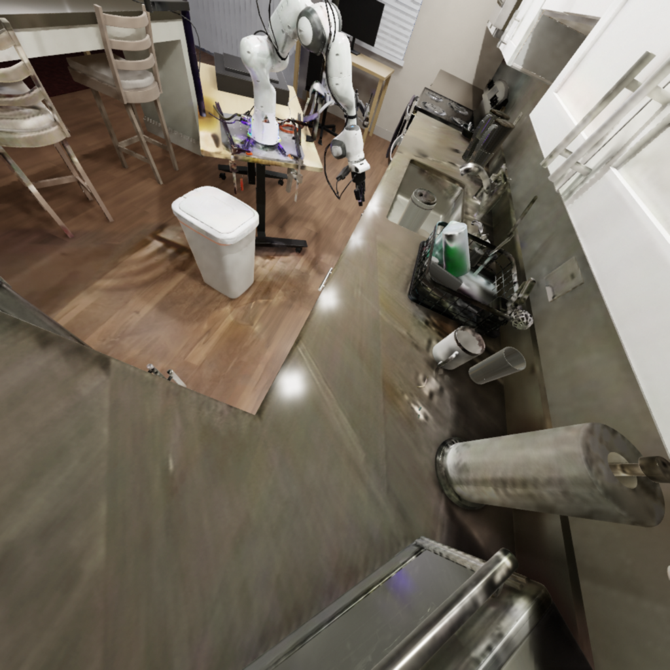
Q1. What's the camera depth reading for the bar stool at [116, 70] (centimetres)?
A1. 147.9 centimetres

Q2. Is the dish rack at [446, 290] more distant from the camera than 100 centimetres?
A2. no

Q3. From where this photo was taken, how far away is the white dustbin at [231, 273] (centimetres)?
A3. 147.0 centimetres

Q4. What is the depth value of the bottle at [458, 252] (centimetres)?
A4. 77.9 centimetres

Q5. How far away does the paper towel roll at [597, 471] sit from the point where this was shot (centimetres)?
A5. 30.2 centimetres

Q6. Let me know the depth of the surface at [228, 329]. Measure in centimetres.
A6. 158.0 centimetres

